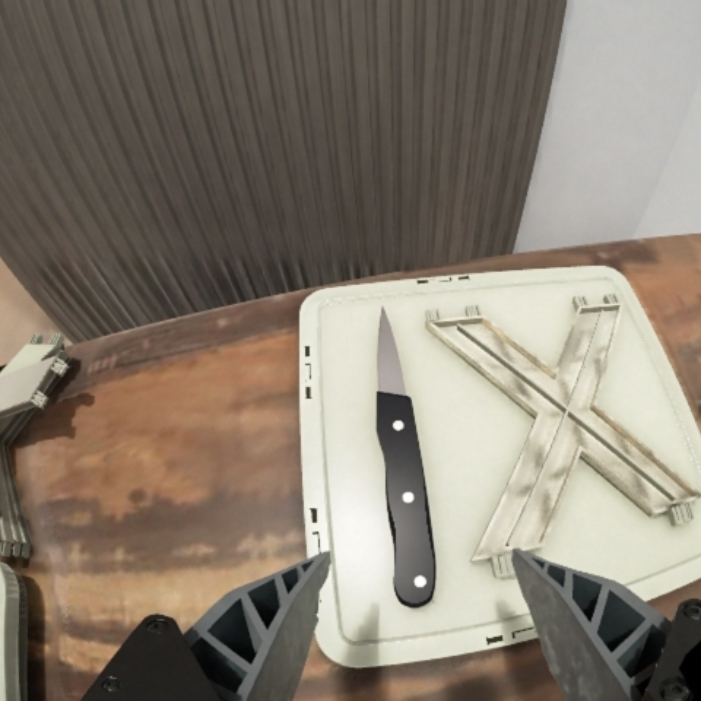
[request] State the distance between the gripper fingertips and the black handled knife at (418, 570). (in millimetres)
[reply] 81mm
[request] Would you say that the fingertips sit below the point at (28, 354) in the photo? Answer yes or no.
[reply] yes
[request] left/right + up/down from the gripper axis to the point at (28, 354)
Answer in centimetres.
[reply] left: 29.6cm; up: 4.8cm
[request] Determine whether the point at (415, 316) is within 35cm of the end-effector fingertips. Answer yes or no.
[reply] yes
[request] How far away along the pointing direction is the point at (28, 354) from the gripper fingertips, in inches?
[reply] 5.0in
